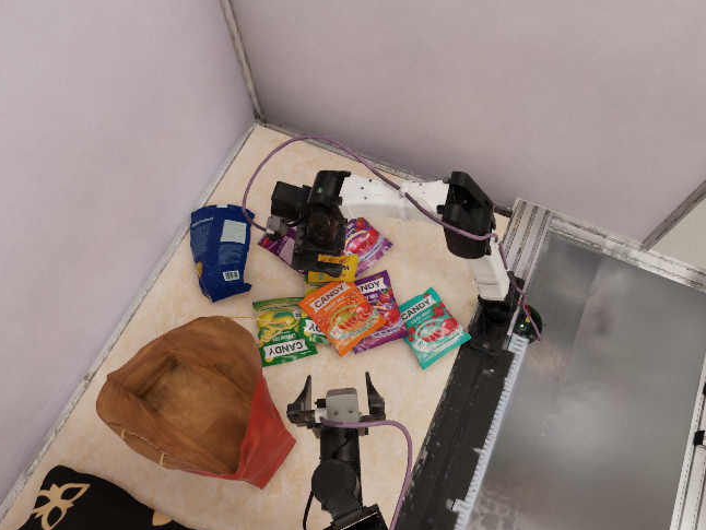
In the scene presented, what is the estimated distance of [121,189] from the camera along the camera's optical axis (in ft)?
3.647

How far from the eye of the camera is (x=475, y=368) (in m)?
1.154

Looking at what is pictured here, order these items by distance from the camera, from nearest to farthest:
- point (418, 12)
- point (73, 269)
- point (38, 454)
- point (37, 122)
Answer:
1. point (37, 122)
2. point (418, 12)
3. point (73, 269)
4. point (38, 454)

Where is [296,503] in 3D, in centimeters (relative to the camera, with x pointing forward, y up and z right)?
(106.1, -47.8, -11.2)

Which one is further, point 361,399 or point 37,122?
point 361,399

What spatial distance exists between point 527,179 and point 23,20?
3.308ft

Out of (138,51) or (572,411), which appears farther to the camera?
(572,411)

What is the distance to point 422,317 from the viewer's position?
1183mm

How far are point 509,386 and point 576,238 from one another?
0.412m

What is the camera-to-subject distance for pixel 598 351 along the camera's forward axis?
45.60 inches

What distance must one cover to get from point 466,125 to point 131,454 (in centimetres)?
100.4

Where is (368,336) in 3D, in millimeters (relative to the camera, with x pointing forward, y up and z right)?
(1175, -158, 36)

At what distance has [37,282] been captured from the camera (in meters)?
0.992

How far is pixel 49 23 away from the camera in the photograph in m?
0.826

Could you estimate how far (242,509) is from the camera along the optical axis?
3.478 ft

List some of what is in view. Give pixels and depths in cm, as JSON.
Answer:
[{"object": "orange snack bag", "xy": [343, 303], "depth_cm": 117.0}, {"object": "purple snack bag", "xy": [392, 329], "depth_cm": 117.9}, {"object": "green snack bag", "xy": [317, 333], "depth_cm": 118.0}, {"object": "teal snack bag", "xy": [442, 329], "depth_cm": 116.6}, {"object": "red paper bag", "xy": [215, 425], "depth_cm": 112.0}, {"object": "blue bag", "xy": [216, 255], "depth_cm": 121.4}]

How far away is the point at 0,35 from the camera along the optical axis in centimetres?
76.4

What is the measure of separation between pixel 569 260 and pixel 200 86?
0.947 metres
